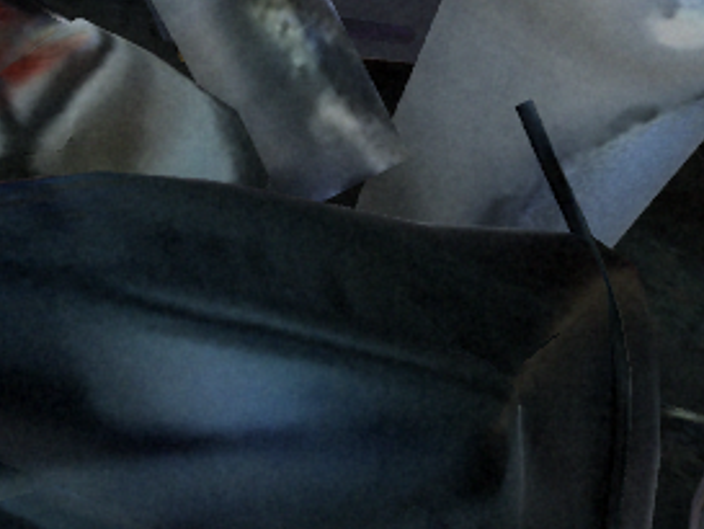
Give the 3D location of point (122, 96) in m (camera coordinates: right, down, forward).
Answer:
(-0.046, -0.033, 0.173)

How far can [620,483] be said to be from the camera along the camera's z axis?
166 mm

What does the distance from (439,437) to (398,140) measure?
0.108 meters

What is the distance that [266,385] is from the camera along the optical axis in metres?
0.099

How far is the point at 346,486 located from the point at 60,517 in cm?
3.1

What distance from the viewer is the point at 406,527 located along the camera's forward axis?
104 mm

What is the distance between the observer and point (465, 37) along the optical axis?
21.9 cm

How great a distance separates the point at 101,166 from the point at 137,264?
0.220ft

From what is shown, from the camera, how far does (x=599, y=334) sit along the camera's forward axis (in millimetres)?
164

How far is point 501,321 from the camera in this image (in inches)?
5.38

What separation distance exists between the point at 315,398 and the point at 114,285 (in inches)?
1.09

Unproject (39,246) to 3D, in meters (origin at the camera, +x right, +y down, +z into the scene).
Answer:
(-0.038, -0.002, 0.106)

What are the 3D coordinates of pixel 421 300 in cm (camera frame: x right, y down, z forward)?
(1.0, 0.5, 12.7)

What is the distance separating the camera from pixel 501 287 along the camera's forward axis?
14.0 centimetres

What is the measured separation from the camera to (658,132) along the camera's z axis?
0.211 meters

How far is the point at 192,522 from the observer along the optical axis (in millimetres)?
92
